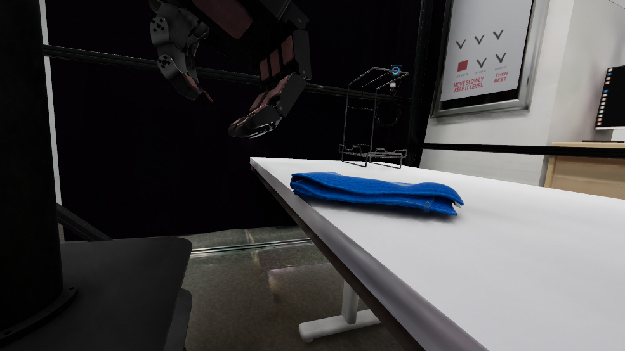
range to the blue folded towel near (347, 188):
0.2 metres.
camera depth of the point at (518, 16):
1.4 metres.
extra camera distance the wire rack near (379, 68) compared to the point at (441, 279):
0.5 metres.
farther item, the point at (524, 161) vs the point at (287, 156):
The point at (287, 156).
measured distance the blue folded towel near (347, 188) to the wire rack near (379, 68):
0.5 metres.
